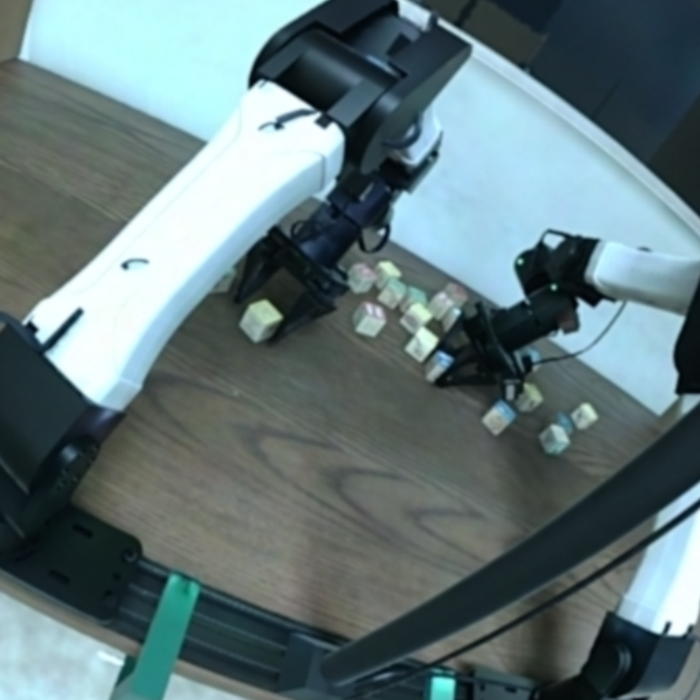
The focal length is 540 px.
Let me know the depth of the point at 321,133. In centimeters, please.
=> 27.9 cm
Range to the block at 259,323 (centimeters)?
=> 59.3 cm
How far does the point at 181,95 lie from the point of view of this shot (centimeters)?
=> 85.5 cm
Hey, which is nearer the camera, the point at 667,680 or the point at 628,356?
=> the point at 667,680
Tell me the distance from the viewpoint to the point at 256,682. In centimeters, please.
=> 33.4 cm
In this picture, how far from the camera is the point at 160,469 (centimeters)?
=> 43.4 cm
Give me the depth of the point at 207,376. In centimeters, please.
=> 53.5 cm
